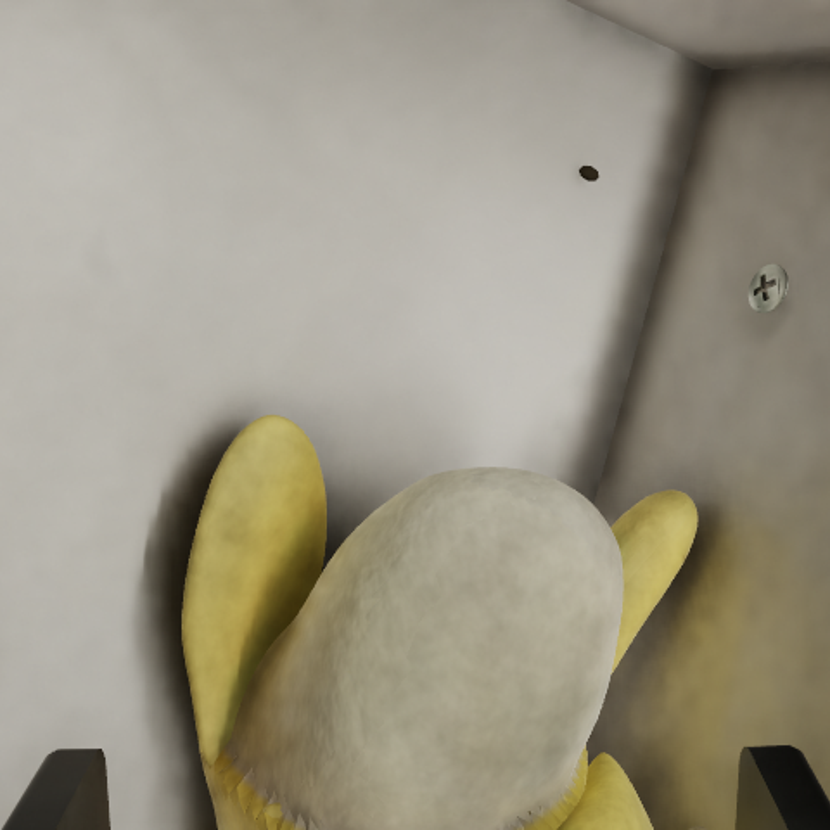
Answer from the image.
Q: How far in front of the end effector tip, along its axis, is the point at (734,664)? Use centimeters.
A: 4.5 cm
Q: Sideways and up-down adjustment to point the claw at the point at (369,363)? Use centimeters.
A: 1.0 cm to the left and 4.2 cm up
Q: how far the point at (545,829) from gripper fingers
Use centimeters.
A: 3.0 cm
